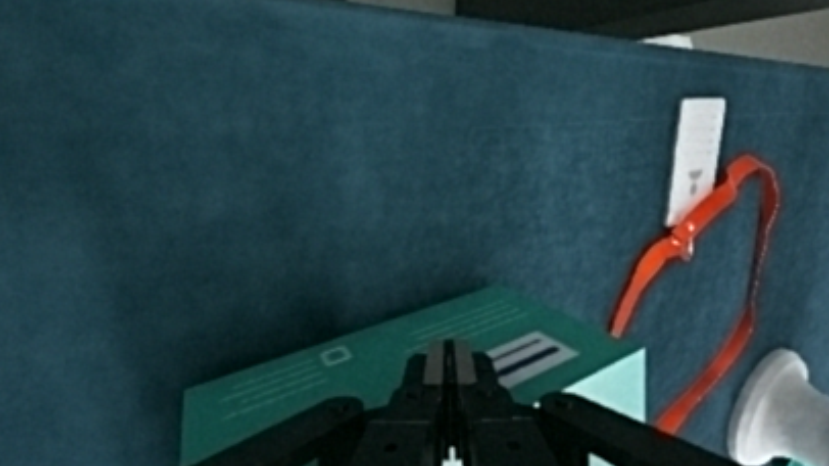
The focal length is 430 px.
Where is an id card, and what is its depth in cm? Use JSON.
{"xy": [695, 123], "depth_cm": 31.8}
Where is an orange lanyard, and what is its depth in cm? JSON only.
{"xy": [693, 225], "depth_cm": 32.7}
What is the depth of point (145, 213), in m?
0.164
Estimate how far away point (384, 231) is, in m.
0.217
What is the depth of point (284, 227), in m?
0.192
